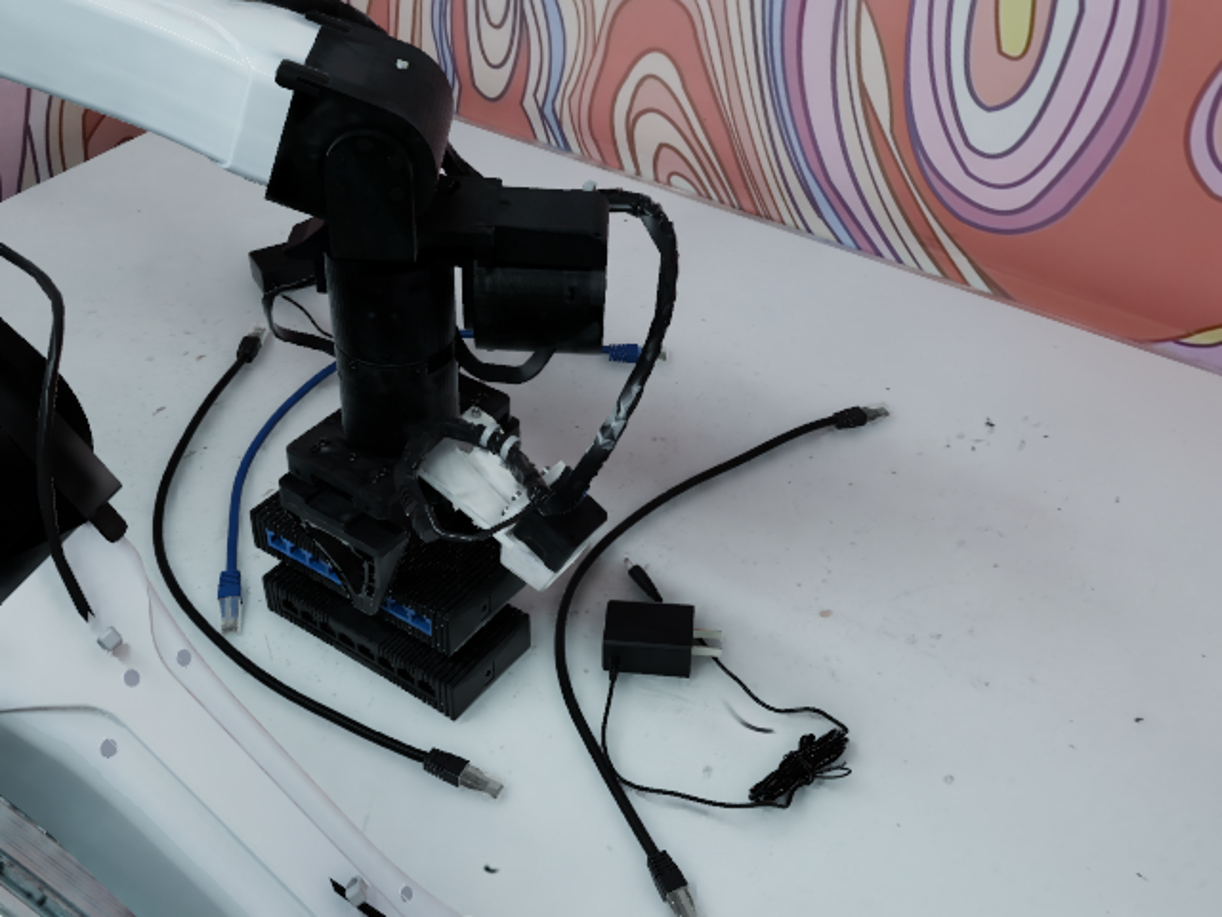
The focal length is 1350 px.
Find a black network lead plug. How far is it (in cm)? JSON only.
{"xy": [485, 780], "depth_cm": 67.5}
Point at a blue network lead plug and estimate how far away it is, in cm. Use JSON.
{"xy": [230, 612], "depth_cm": 75.9}
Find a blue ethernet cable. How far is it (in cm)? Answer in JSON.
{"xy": [327, 371], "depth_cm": 93.9}
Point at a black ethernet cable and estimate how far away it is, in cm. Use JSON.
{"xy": [613, 537], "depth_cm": 82.0}
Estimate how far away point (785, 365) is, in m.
0.971
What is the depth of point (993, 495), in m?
0.865
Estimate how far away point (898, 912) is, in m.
0.633
